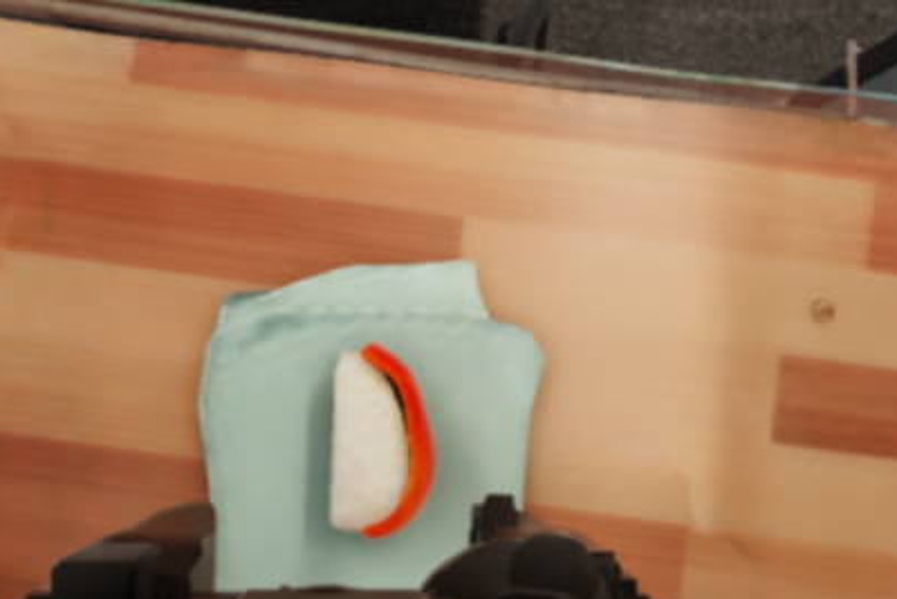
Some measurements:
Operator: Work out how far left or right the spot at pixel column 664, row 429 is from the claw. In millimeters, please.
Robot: Right 102 mm
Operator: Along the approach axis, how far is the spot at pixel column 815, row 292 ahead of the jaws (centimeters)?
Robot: 10.0 cm
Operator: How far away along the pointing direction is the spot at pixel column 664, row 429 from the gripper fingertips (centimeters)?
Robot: 10.0 cm
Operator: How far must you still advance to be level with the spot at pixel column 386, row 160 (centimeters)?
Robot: 9.9 cm
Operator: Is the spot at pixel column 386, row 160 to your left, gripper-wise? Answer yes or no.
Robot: No
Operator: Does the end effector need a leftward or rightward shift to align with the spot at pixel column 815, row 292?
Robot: Right
